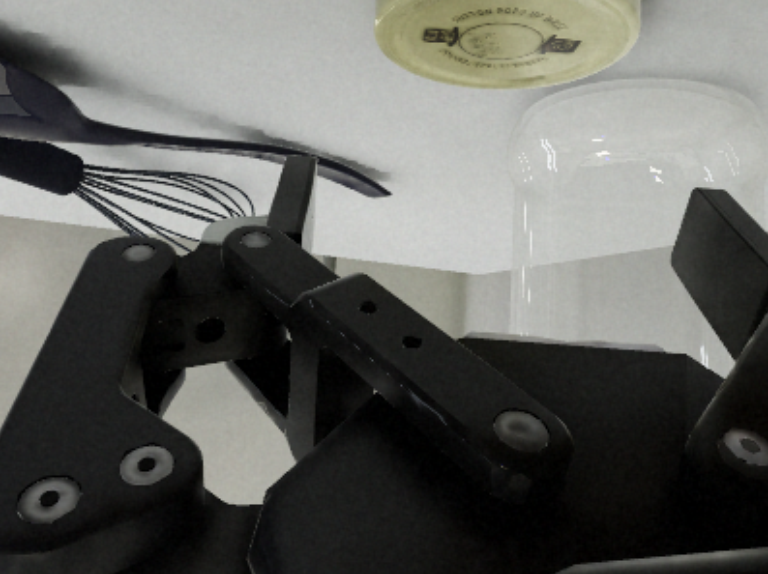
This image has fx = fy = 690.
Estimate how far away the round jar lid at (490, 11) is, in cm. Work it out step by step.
True span ≈ 6.1 cm
Edge pixels: (375, 11), (640, 11)
Span in pixels = 640 − 375 = 265 px
Depth = focal length × true span / span in pixels = 690 × 6.1 / 265 = 15.9 cm
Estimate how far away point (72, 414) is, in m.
0.08
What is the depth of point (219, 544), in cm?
7.6
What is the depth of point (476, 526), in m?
0.07
